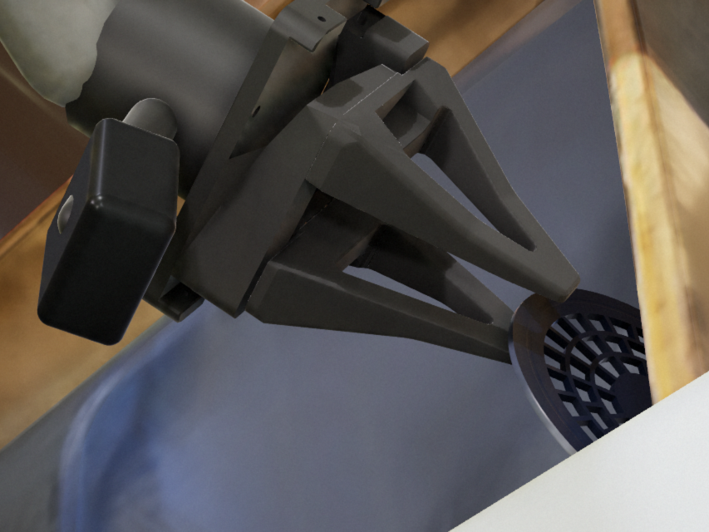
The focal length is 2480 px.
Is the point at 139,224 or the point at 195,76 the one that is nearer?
the point at 139,224

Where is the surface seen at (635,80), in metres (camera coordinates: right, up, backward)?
(0.088, 0.058, -0.776)

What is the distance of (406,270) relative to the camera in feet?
2.350

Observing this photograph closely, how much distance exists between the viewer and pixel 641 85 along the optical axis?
77.1cm

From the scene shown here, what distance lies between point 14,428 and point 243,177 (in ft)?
1.611

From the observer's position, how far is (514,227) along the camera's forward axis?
68.8 cm

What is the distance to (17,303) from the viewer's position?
3.624 ft

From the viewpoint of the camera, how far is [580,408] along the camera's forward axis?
0.678 m

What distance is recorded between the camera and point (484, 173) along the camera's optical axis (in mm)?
692

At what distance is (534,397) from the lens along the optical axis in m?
0.667

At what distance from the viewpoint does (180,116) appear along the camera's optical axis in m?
0.678

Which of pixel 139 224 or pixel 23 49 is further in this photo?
pixel 23 49

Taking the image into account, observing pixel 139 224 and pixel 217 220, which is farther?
pixel 217 220

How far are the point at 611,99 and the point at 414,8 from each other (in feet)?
0.894

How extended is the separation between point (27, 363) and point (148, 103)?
0.464 m

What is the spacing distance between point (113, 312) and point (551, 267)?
131mm

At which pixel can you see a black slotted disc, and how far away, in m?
(532, 375), 0.676 m

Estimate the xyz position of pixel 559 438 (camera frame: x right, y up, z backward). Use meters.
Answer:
(0.055, -0.046, -0.661)
